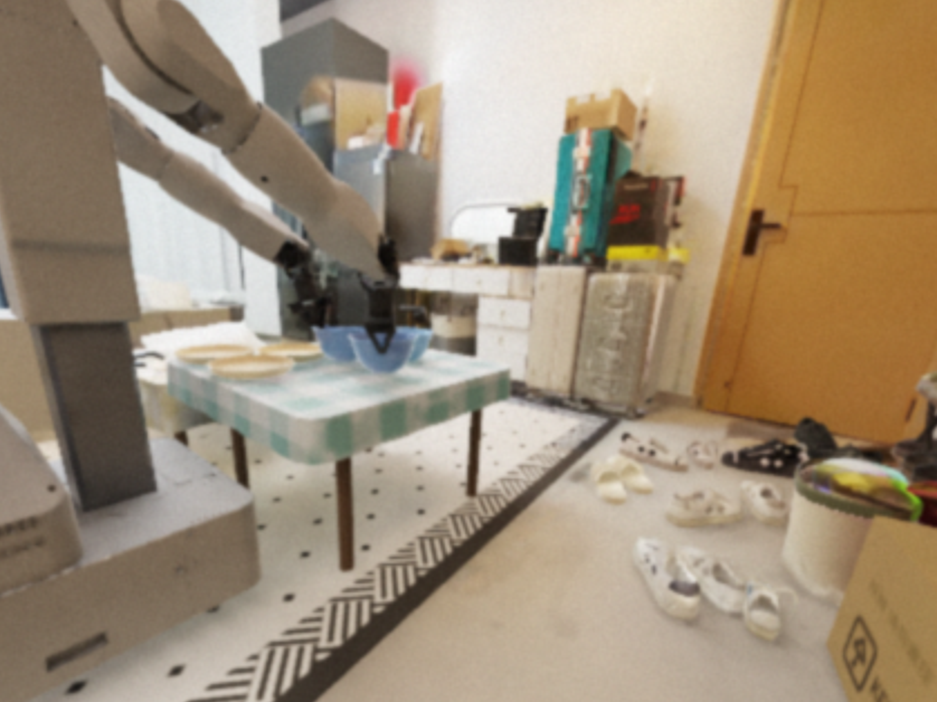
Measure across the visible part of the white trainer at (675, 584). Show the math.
True span ≈ 23.0 cm
Endpoints: (647, 536), (695, 616)
Span in pixels = sqrt((695 - 647)^2 + (616 - 536)^2) = 93 px
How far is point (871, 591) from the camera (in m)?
0.775
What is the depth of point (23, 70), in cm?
61.0
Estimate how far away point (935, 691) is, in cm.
57.6
